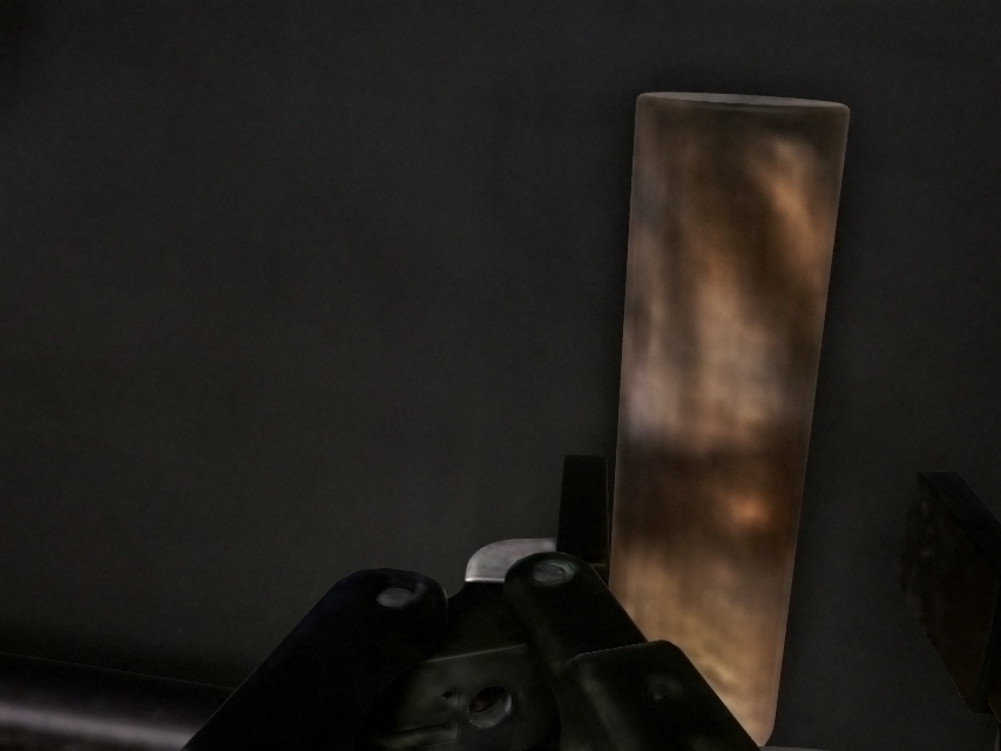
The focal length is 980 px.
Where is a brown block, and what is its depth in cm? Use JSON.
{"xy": [712, 217], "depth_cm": 14.6}
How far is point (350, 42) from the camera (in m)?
0.168
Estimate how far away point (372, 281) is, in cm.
18.2
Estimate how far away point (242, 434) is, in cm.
19.1
